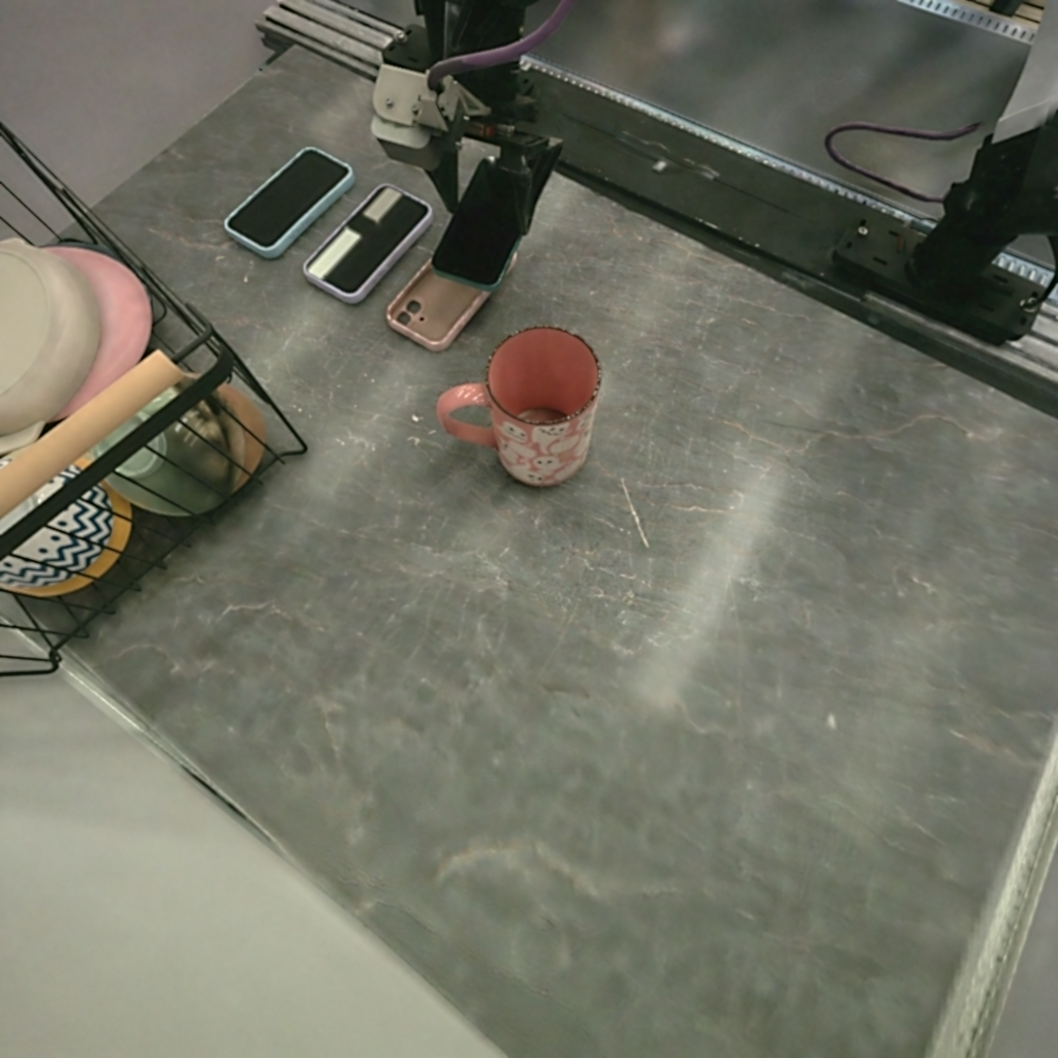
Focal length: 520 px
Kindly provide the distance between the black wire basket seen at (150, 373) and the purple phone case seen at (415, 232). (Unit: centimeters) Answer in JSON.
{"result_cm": 37.7}
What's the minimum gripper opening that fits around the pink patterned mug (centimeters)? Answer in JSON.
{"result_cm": 10.2}
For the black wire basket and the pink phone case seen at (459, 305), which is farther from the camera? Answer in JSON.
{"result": "pink phone case"}
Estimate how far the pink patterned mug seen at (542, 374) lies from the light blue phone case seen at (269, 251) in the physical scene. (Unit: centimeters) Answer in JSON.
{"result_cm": 36.2}
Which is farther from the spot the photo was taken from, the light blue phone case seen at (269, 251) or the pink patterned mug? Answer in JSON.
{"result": "light blue phone case"}
